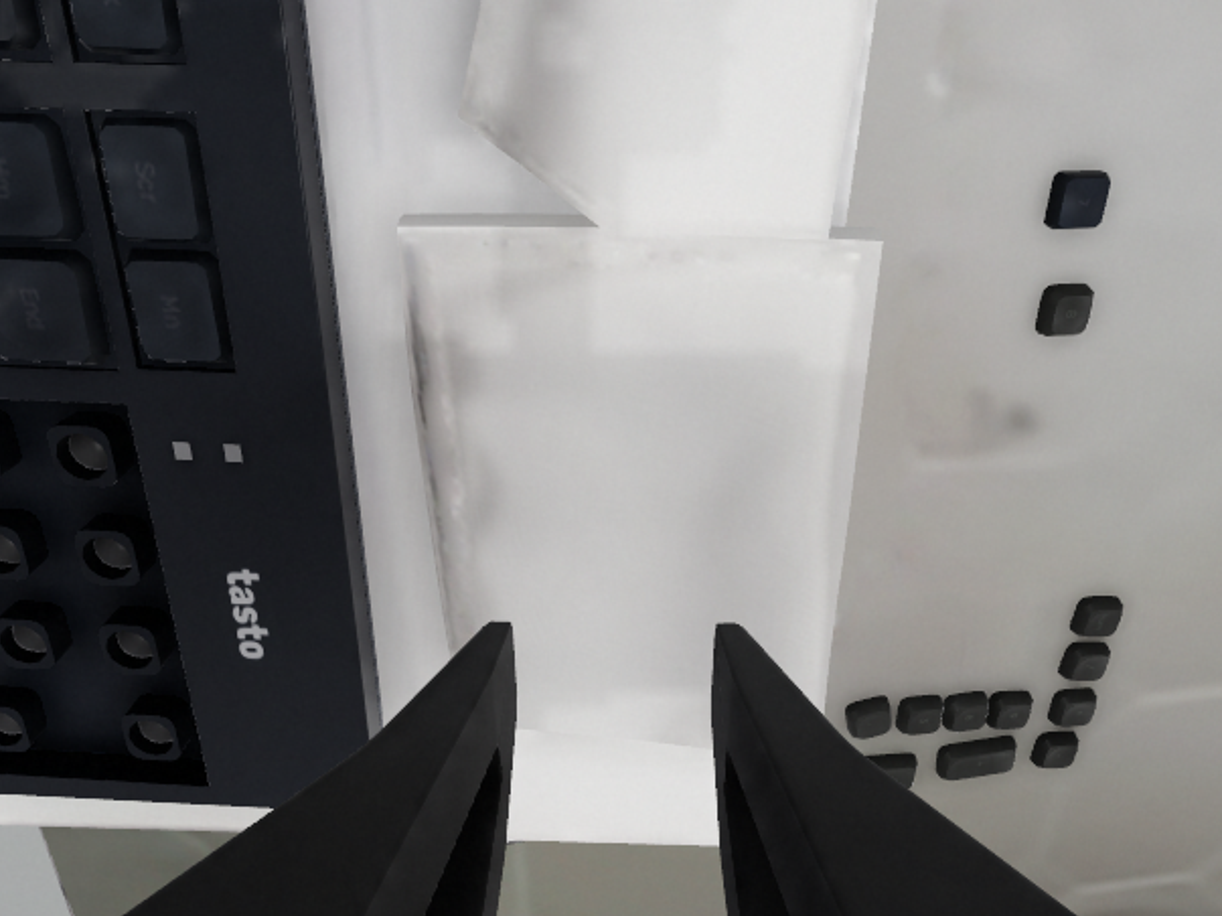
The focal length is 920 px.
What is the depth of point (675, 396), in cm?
14.2
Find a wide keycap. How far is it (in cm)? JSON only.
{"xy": [951, 762], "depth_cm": 40.2}
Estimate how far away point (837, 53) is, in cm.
12.0
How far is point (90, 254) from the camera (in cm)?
13.0
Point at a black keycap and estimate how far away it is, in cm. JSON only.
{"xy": [1056, 309], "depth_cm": 31.1}
